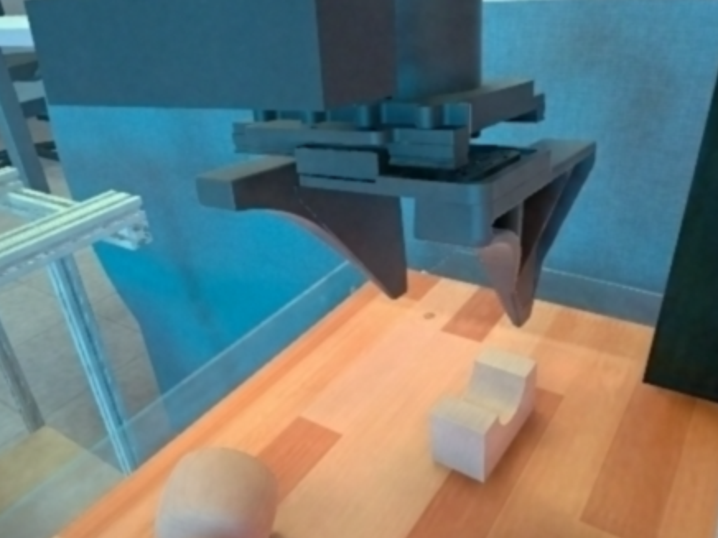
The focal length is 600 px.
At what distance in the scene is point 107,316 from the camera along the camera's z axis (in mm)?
1511

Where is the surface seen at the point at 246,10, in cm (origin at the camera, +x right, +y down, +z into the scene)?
(-2.0, -4.6, 10.7)

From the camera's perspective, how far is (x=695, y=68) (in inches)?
14.73

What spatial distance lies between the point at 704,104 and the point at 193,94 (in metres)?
0.36

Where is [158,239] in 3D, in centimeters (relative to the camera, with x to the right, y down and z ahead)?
(-26.1, -3.9, 78.6)

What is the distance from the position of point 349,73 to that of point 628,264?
1.259 feet

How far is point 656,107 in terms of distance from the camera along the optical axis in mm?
392

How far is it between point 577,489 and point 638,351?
117mm

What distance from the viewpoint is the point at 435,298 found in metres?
0.43

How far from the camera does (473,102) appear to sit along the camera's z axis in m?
0.17

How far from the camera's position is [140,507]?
0.29m

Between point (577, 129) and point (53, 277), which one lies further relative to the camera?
point (53, 277)

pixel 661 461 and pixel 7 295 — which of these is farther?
pixel 7 295

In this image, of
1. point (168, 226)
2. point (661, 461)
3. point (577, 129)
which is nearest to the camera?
point (661, 461)

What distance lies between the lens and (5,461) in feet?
2.78

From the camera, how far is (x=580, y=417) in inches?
12.34

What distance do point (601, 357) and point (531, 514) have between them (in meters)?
0.12
